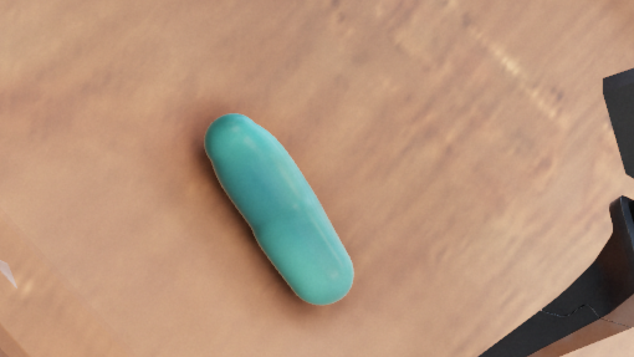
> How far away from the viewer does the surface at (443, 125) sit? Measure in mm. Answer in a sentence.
It's 955mm away.
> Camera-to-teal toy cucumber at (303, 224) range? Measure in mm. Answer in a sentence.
The camera is 885mm from the teal toy cucumber at (303, 224).
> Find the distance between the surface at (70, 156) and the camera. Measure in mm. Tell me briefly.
Roughly 879mm from the viewpoint.
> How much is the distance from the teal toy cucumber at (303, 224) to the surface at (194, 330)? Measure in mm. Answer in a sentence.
They're about 49mm apart.
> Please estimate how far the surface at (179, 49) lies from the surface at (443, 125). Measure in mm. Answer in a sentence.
They're about 102mm apart.
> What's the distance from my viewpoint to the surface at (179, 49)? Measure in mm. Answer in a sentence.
Its depth is about 913mm.
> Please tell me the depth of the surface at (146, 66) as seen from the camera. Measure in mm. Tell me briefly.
Approximately 904mm.
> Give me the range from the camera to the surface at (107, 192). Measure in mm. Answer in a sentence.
That's 881mm.
